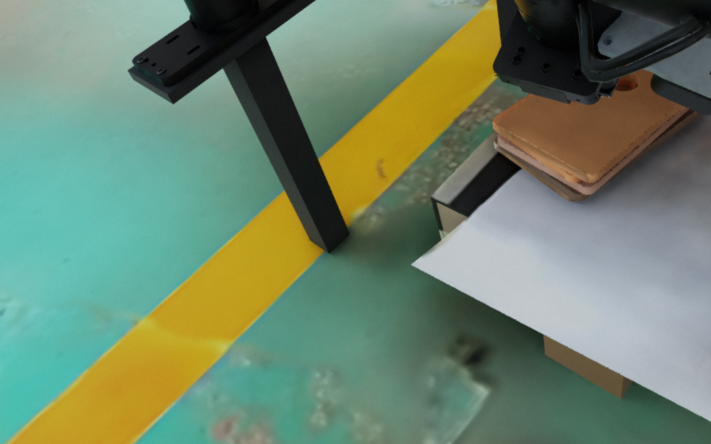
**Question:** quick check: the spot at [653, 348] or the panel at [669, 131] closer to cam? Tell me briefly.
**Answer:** The spot at [653, 348].

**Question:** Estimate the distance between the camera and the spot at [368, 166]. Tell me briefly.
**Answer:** Somewhere near 0.972 metres.

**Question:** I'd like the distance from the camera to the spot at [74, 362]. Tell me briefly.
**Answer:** 0.873 metres from the camera.

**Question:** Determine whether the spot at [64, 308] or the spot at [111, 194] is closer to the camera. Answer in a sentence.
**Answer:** The closer one is the spot at [64, 308].

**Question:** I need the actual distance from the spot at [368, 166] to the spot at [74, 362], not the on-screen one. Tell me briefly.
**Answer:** Approximately 0.501 metres.

